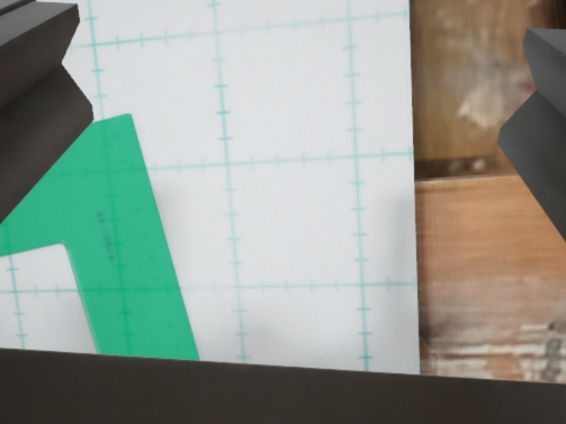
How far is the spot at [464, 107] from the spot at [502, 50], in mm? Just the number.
25

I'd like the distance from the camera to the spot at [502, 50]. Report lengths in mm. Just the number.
203

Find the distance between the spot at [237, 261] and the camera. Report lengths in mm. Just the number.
219

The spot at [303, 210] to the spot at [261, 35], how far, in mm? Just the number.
67

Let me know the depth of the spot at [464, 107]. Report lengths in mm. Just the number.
209

